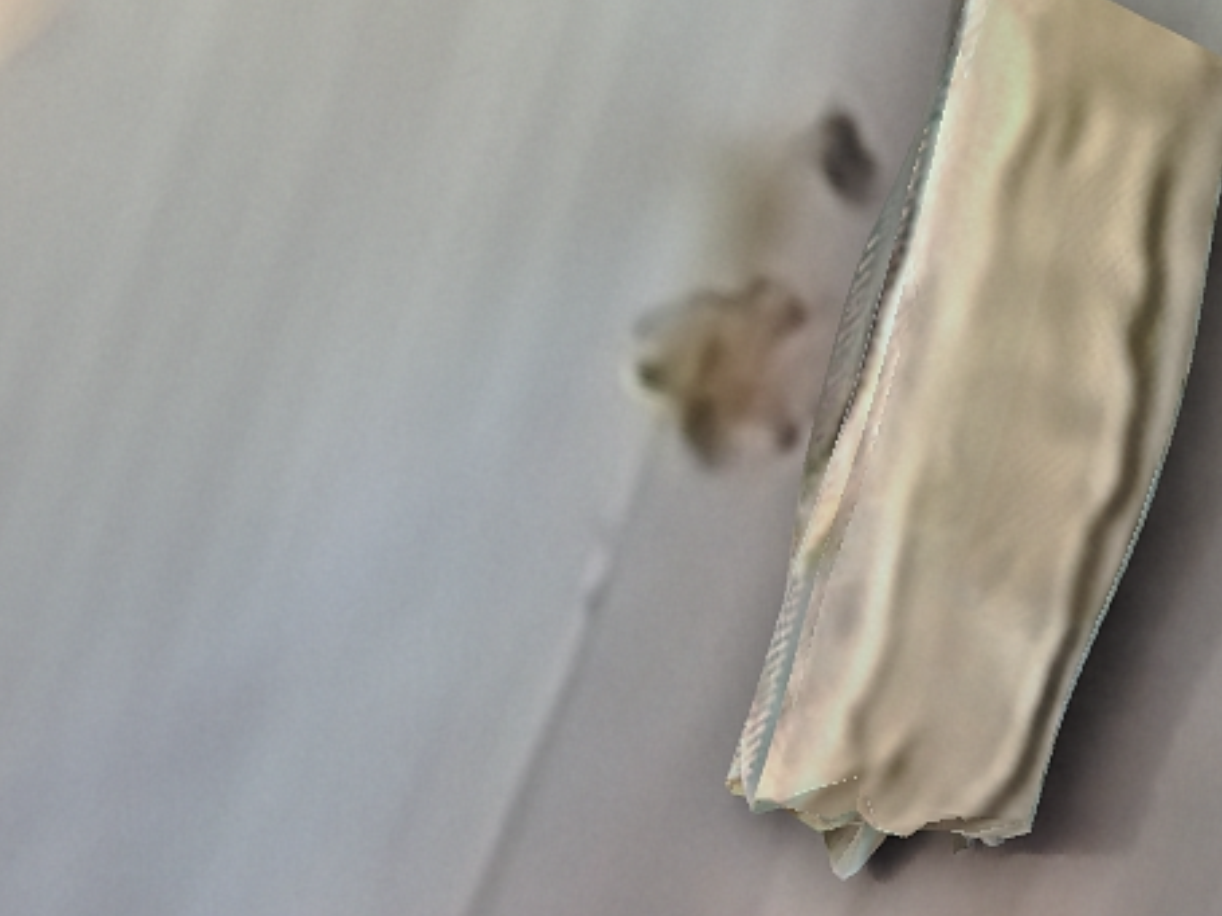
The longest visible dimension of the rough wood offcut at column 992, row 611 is 2.4 inches.
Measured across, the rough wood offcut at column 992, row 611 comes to 0.9 inches.
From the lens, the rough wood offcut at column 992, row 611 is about 5.1 inches away.
